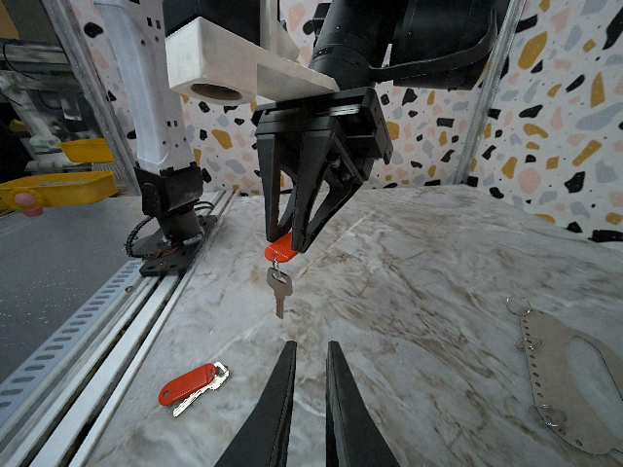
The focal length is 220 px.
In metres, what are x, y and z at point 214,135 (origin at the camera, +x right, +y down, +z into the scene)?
(-0.278, -0.281, 0.636)

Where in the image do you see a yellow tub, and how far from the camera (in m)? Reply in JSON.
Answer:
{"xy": [98, 152], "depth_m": 0.738}

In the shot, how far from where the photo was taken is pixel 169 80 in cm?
9.9

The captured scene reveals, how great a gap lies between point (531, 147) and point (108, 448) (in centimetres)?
85.9

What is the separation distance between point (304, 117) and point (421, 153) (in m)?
0.690

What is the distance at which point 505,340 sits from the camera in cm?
24.3

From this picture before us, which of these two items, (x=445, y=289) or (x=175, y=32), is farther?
(x=445, y=289)

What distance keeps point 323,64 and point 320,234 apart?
0.315m

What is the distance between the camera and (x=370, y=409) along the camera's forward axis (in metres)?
0.191

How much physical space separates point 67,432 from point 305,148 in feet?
0.976

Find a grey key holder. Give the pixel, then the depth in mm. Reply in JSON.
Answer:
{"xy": [585, 422], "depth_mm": 177}

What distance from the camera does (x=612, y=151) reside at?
1.311 ft

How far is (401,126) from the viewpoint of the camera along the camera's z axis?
665 mm

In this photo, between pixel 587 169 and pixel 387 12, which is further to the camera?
pixel 587 169

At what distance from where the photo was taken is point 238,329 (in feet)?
0.862

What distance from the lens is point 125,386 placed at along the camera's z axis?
0.212m

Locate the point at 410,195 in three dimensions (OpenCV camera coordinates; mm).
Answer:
(278, -108, 625)

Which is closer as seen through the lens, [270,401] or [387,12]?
[270,401]

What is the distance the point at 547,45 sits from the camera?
483 mm
